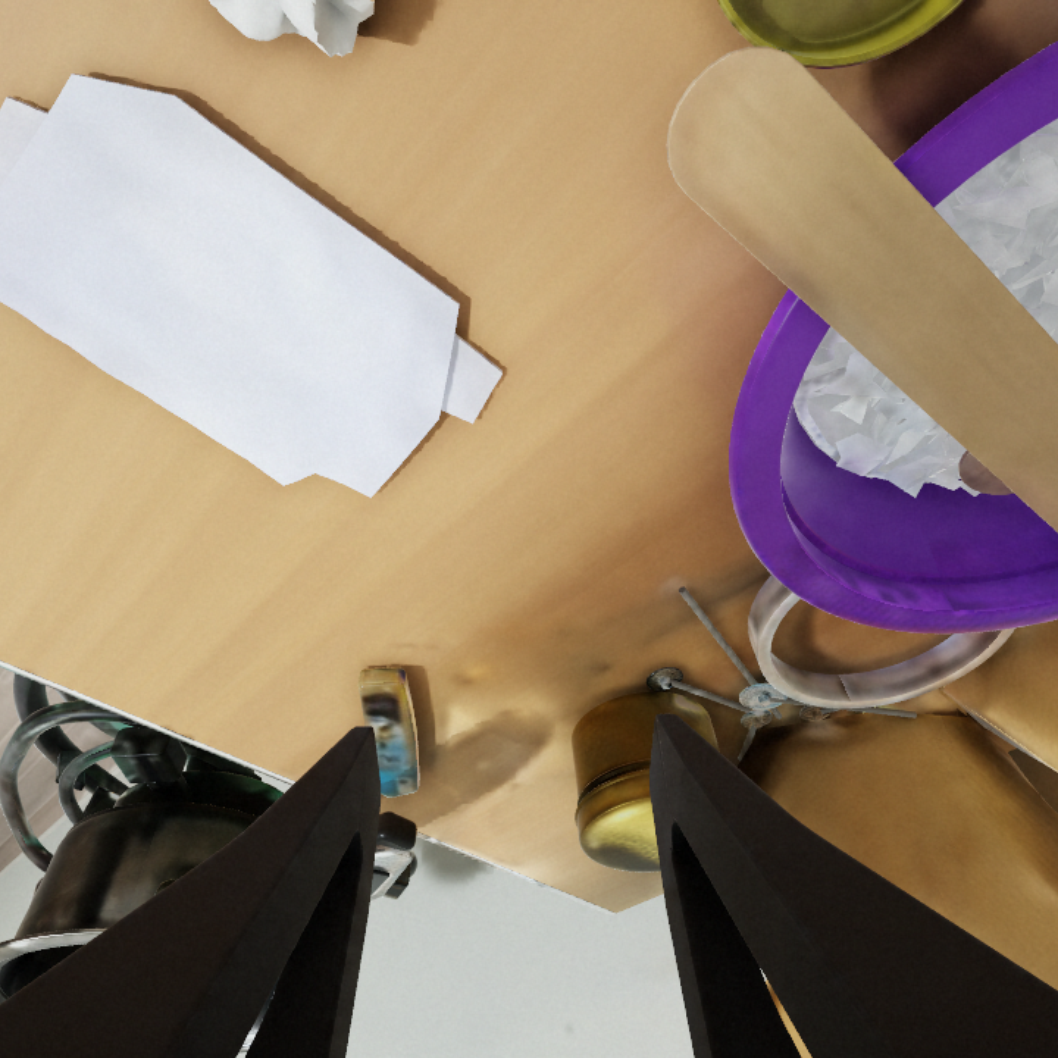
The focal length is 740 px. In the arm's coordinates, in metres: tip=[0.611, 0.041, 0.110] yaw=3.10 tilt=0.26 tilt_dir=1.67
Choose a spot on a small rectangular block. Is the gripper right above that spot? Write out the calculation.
Small rectangular block: at (394, 733)
Where the gripper would land: (490, 335)
Error right in the picture ~ -0.048 m
Error up in the picture ~ -0.181 m
Picture right, in the arm's axes = (cos(yaw), sin(yaw)) = (cos(3.10), sin(3.10)) = (-0.999, 0.042)
Picture up, in the arm's axes = (-sin(yaw), cos(yaw)) = (-0.042, -0.999)
Move = error right * picture right + error up * picture up = -0.048 * (-0.999, 0.042) + (-0.181) * (-0.042, -0.999) = (0.056, 0.179) m
New position = tip + move = (0.611, 0.041) + (0.056, 0.179) = (0.667, 0.220) m
Length of the move = sqrt(0.056**2 + 0.179**2) = 0.188 m
Lined up (within 0.02 m)? 0.188 >= 0.02, so no
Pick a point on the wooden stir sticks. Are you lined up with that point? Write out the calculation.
Wooden stir sticks: at (766, 193)
Where the gripper would land: (490, 335)
Error right in the picture ~ 0.049 m
Error up in the picture ~ 0.055 m
Picture right, in the arm's axes = (cos(yaw), sin(yaw)) = (cos(3.10), sin(3.10)) = (-0.999, 0.042)
Picture up, in the arm's axes = (-sin(yaw), cos(yaw)) = (-0.042, -0.999)
Move = error right * picture right + error up * picture up = 0.049 * (-0.999, 0.042) + 0.055 * (-0.042, -0.999) = (-0.051, -0.053) m
New position = tip + move = (0.611, 0.041) + (-0.051, -0.053) = (0.560, -0.012) m
Length of the move = sqrt((-0.051)**2 + (-0.053)**2) = 0.074 m
Lined up (within 0.02 m)? 0.074 >= 0.02, so no
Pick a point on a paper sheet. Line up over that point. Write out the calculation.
Paper sheet: at (3, 140)
Where the gripper would land: (490, 335)
Error right in the picture ~ -0.114 m
Error up in the picture ~ 0.056 m
Picture right, in the arm's axes = (cos(yaw), sin(yaw)) = (cos(3.10), sin(3.10)) = (-0.999, 0.042)
Picture up, in the arm's axes = (-sin(yaw), cos(yaw)) = (-0.042, -0.999)
Move = error right * picture right + error up * picture up = -0.114 * (-0.999, 0.042) + 0.056 * (-0.042, -0.999) = (0.112, -0.061) m
New position = tip + move = (0.611, 0.041) + (0.112, -0.061) = (0.723, -0.020) m
Length of the move = sqrt(0.112**2 + (-0.061)**2) = 0.128 m
Lined up to begin with (within 0.02 m)? 0.128 >= 0.02, so no
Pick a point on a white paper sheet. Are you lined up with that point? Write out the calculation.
White paper sheet: at (257, 282)
Where the gripper would land: (490, 335)
Error right in the picture ~ -0.061 m
Error up in the picture ~ 0.020 m
Picture right, in the arm's axes = (cos(yaw), sin(yaw)) = (cos(3.10), sin(3.10)) = (-0.999, 0.042)
Picture up, in the arm's axes = (-sin(yaw), cos(yaw)) = (-0.042, -0.999)
Move = error right * picture right + error up * picture up = -0.061 * (-0.999, 0.042) + 0.020 * (-0.042, -0.999) = (0.060, -0.023) m
New position = tip + move = (0.611, 0.041) + (0.060, -0.023) = (0.671, 0.018) m
Length of the move = sqrt(0.060**2 + (-0.023)**2) = 0.064 m
Lined up (within 0.02 m)? 0.064 >= 0.02, so no
